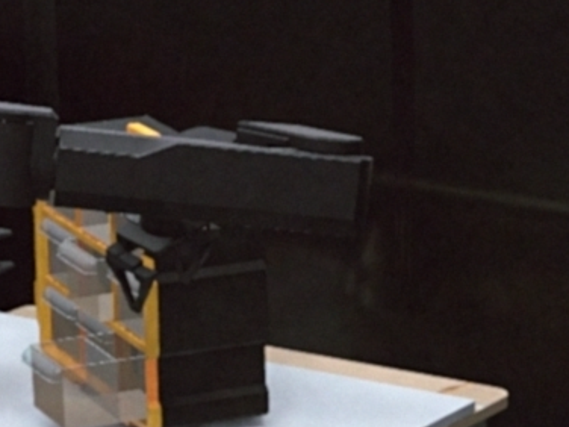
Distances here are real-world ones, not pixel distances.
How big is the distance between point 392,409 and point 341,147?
72.4 centimetres

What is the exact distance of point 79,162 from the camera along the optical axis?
3.603m

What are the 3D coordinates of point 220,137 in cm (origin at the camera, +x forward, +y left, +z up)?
(383.3, 7.3, 8.6)

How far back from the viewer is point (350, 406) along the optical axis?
14.077ft

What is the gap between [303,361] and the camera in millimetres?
4532

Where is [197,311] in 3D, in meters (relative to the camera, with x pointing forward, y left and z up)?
(4.148, 0.106, -0.119)

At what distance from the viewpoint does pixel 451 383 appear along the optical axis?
442.3 centimetres

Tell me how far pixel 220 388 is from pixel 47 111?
0.683 metres

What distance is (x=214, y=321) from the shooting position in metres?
4.161

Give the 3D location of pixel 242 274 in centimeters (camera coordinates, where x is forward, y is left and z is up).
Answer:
(416.3, 5.1, -7.5)

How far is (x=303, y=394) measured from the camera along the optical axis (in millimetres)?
4343

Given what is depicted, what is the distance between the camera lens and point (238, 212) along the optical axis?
11.890 feet

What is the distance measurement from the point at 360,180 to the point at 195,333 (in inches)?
22.89

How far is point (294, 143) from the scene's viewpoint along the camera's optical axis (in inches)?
143.51

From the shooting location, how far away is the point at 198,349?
4.162 meters
